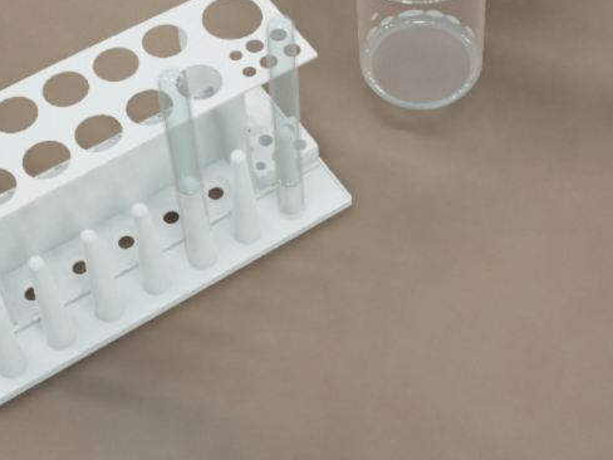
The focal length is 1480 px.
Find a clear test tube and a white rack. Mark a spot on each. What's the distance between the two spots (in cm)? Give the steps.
Clear test tube: at (283, 156), depth ≈ 75.6 cm
White rack: at (77, 200), depth ≈ 77.3 cm
Gap in the image plane ≈ 11.1 cm
Depth gap = 77.3 - 75.6 = 1.7 cm
Distance = √(gap in the image plane² + depth gap²) = √(11.1² + 1.7²) = 11.2 cm
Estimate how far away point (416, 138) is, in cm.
84.0
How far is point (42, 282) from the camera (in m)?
0.711
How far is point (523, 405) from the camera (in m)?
0.741
